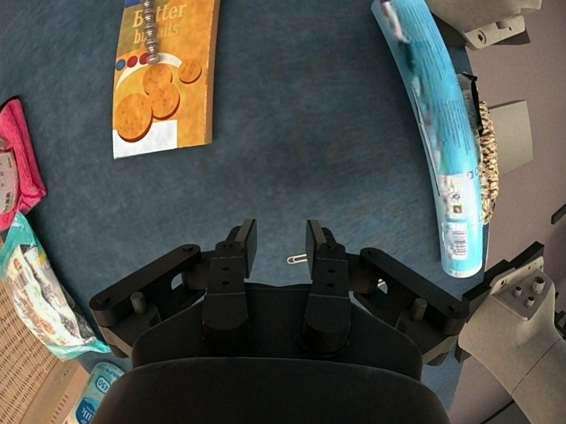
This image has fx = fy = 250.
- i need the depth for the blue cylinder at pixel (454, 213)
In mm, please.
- 203 millimeters
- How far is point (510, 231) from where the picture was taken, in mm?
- 1149 millimeters
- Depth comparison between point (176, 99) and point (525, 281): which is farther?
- point (525, 281)
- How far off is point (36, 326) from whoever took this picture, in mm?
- 216 millimeters
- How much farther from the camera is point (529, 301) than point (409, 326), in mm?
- 142 millimeters
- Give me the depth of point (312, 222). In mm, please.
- 149 millimeters
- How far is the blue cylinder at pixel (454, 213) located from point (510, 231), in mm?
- 1624 millimeters
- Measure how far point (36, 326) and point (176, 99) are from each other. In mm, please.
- 390 millimeters
